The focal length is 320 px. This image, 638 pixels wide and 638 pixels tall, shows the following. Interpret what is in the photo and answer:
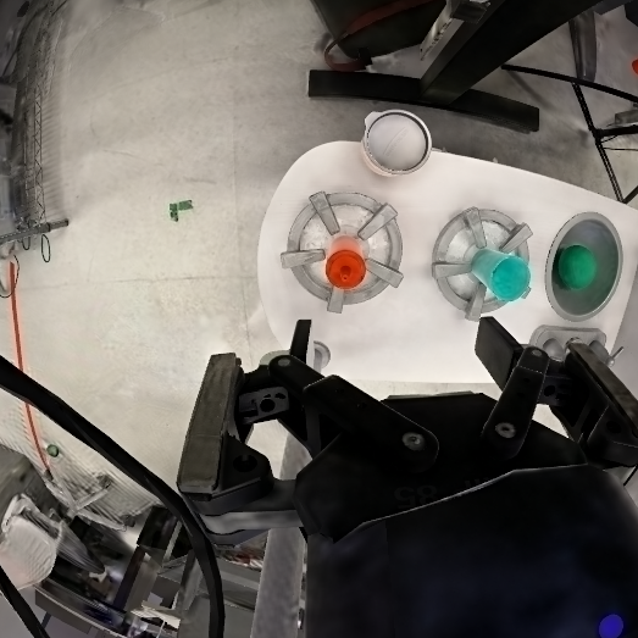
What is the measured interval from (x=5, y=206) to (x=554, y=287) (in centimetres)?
136.0

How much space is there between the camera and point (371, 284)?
37.4cm

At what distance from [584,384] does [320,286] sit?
306 mm

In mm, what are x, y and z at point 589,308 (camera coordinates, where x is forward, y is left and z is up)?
(376, -417, 16)

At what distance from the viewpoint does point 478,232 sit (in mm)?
322

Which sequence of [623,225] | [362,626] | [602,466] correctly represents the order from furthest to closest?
1. [623,225]
2. [602,466]
3. [362,626]

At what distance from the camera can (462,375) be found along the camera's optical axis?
42.3 cm

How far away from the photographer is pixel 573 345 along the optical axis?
10.4cm

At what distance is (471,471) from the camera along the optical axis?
0.221 ft

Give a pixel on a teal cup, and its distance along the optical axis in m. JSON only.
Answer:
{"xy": [508, 283], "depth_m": 0.319}

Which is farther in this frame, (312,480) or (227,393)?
(227,393)

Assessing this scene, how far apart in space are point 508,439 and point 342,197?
1.022 ft

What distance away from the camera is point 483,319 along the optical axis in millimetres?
148

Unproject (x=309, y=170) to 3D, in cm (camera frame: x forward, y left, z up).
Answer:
(33.3, 1.2, 16.5)

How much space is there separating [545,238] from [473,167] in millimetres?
138

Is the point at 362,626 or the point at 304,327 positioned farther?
the point at 304,327

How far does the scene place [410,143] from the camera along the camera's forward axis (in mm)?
270

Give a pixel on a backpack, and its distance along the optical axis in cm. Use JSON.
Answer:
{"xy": [369, 15], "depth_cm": 49.9}

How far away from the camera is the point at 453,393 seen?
0.098m
